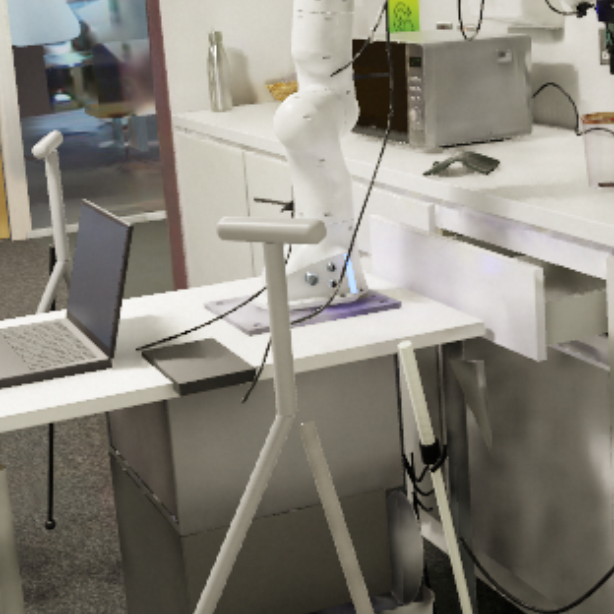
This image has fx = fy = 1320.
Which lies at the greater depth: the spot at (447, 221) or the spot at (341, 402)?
spot at (447, 221)
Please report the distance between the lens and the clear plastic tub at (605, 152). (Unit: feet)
7.9
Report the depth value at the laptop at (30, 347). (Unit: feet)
7.5
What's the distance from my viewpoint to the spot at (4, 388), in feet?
7.0
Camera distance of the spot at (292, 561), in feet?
7.5
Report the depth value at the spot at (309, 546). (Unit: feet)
7.6
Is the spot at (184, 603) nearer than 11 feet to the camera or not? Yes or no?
yes
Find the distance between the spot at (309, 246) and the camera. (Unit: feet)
7.9
